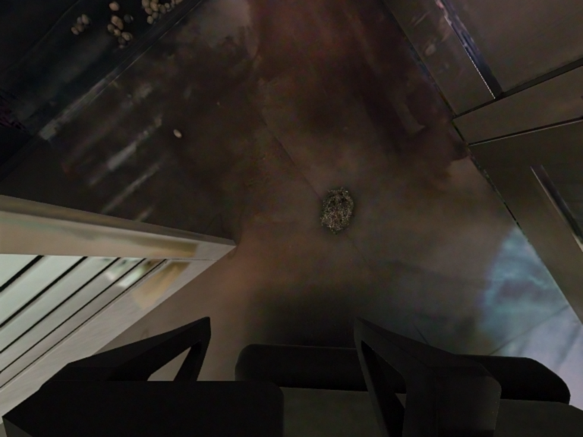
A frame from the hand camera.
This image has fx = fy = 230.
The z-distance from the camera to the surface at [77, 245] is 8 inches.
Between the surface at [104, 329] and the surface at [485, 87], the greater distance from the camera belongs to the surface at [104, 329].
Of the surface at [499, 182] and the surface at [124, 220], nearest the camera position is the surface at [124, 220].
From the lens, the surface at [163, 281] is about 14 inches away.
